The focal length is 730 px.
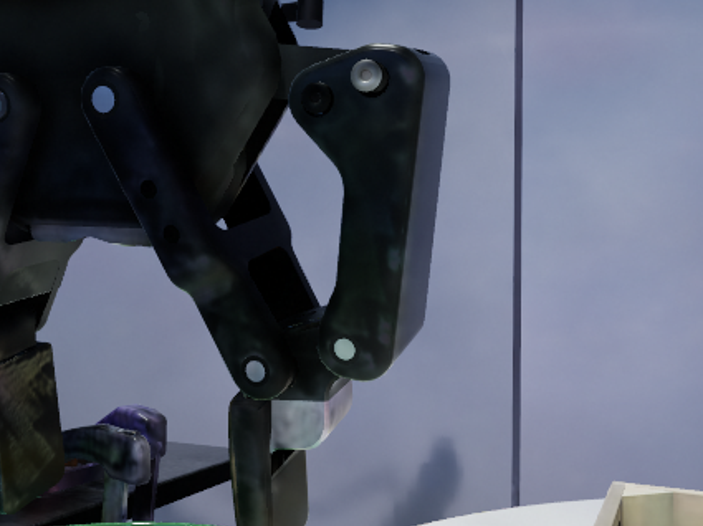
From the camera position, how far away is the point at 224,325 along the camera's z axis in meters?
0.14

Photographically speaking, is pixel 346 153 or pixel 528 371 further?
pixel 528 371

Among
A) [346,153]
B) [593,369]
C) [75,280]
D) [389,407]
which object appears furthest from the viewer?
[75,280]

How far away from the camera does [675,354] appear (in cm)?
116.4

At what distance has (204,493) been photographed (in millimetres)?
1429

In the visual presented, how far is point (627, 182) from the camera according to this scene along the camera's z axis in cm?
120.9

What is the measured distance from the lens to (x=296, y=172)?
4.652 ft

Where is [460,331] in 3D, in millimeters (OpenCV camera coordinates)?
(190, 119, 1284)

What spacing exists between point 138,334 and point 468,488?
0.73 meters

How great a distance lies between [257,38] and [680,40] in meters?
1.25

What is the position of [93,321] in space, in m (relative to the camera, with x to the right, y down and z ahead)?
(-0.548, 0.124, 1.554)

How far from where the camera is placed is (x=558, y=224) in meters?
1.24

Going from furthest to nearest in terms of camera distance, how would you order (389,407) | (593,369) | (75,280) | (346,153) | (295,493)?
(75,280)
(389,407)
(593,369)
(295,493)
(346,153)

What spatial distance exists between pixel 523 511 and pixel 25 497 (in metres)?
0.49

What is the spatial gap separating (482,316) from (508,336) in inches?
2.20

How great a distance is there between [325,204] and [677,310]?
63.7cm

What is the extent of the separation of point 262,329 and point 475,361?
3.833 feet

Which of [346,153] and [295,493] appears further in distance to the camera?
[295,493]

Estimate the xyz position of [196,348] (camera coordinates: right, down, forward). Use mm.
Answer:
(-310, 170, 1463)

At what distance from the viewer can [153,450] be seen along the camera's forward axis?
1.572 feet

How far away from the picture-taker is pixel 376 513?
1.31m

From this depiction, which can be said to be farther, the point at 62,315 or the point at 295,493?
the point at 62,315

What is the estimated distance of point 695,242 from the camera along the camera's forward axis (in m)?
1.17
